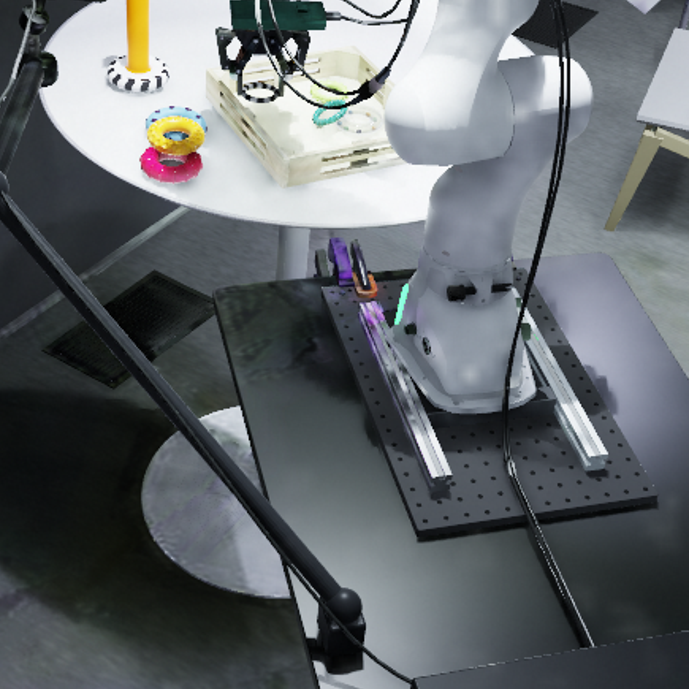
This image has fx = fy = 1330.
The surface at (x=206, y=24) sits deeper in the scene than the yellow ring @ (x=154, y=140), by 0.41 meters.
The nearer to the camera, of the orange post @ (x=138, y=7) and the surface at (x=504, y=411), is the surface at (x=504, y=411).
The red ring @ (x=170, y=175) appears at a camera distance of 2.02 meters.
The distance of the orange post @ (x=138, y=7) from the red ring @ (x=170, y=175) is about 0.33 meters.
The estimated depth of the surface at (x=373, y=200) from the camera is 2.05 meters.
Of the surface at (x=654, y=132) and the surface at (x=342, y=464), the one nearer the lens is the surface at (x=342, y=464).
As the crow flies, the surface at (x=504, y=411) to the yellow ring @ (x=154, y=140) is 0.76 meters.
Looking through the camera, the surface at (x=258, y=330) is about 1.79 meters away.
